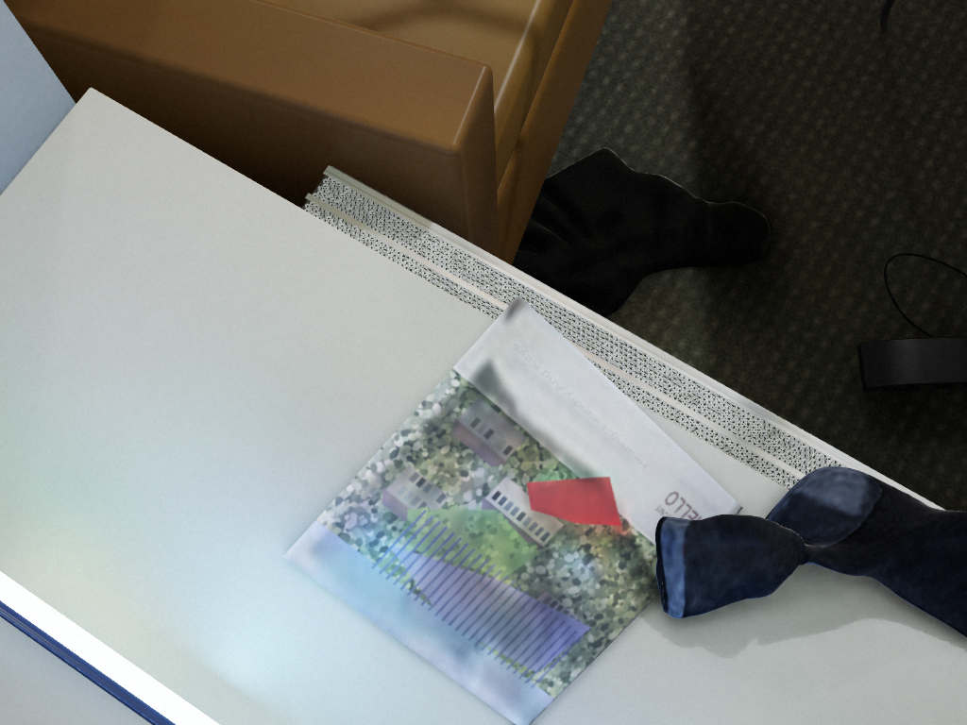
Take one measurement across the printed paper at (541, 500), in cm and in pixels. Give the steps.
Actual size: about 24.5 cm
Edge pixels: (409, 647), (631, 400)
Apparent size = sqrt((631 - 409)^2 + (647 - 400)^2) = 332 px
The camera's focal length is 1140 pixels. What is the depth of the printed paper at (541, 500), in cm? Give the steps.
Distance from the camera = focal length * actual size / apparent size = 1140 * 24.5 / 332 = 84.1 cm
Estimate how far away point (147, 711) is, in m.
0.76
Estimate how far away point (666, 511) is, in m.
0.84
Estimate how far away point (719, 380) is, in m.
1.68
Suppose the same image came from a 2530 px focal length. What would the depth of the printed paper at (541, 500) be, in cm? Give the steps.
Distance from the camera = focal length * actual size / apparent size = 2530 * 24.5 / 332 = 186.7 cm
